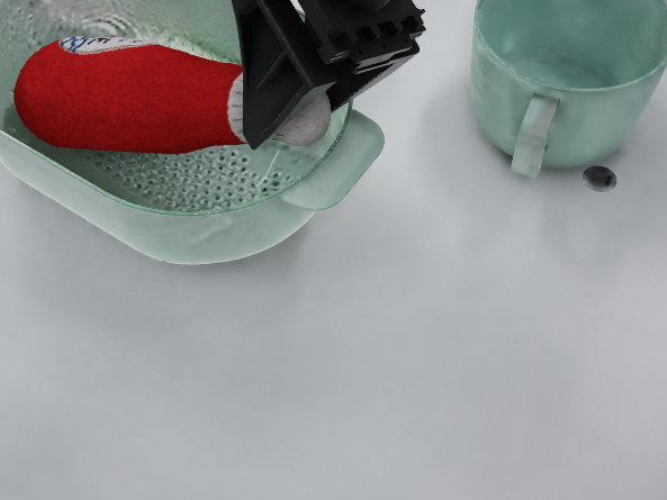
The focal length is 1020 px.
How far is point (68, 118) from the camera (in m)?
0.631
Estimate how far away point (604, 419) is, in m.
0.562
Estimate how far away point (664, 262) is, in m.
0.622
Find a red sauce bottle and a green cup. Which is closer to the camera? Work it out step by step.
Red sauce bottle: pixel (141, 116), depth: about 60.1 cm
Green cup: pixel (600, 26), depth: about 70.0 cm
Depths: 60.1 < 70.0
Answer: red sauce bottle
